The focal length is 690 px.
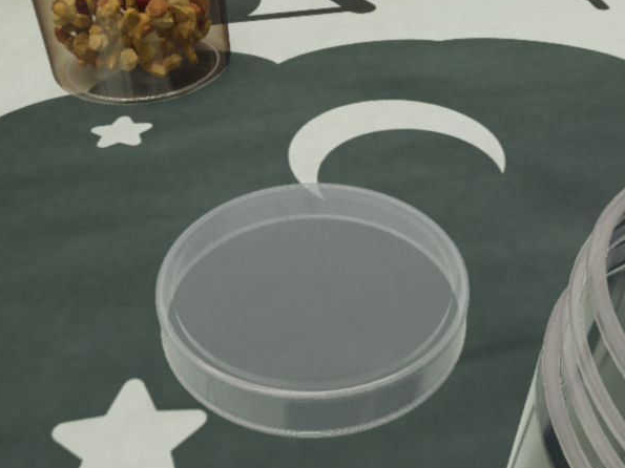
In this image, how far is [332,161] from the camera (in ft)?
0.836

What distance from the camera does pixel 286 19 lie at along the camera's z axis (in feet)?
1.172

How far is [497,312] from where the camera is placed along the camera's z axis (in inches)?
7.63

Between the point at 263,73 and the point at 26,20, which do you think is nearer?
the point at 263,73

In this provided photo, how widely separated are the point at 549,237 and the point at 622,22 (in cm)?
18.4

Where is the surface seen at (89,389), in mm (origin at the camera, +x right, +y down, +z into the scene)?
(-57, 40, 176)

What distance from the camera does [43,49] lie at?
1.098ft

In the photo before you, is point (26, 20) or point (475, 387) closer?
point (475, 387)

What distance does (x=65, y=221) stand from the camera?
23.0 centimetres

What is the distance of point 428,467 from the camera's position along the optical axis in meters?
0.157

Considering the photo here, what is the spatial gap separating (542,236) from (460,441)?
0.084 m

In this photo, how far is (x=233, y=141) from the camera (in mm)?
267

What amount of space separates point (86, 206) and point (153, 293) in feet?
0.174

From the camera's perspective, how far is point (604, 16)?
0.352 m

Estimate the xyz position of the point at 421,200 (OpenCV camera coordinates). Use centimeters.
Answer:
(3.7, -1.1, 23.5)

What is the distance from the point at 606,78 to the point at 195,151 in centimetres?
18.0

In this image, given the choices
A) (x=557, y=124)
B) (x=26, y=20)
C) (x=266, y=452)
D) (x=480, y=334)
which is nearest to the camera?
(x=266, y=452)

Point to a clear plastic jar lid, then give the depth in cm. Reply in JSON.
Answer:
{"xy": [333, 280], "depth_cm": 18.3}
